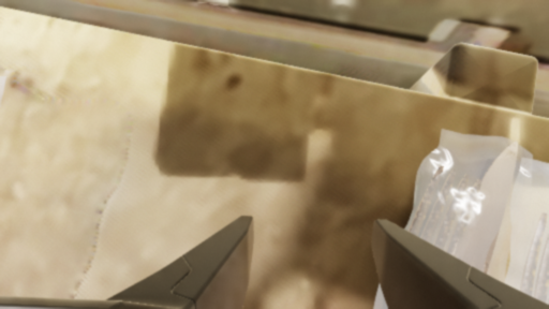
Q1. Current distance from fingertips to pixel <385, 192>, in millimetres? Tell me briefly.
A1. Straight-line range from the fingertips to pixel <385, 192>: 50mm.

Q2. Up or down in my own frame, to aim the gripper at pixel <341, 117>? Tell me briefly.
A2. The gripper should go up.

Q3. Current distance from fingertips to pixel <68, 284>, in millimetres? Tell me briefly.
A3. Straight-line range from the fingertips to pixel <68, 284>: 113mm.

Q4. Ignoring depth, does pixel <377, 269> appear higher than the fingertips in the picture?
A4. No.

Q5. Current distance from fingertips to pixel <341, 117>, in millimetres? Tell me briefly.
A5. Straight-line range from the fingertips to pixel <341, 117>: 61mm.

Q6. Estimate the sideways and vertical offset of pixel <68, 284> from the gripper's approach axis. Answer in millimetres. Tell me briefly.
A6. Shift 104mm left and 39mm down.

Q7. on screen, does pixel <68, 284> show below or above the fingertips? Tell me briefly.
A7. In the frame, pixel <68, 284> is below the fingertips.

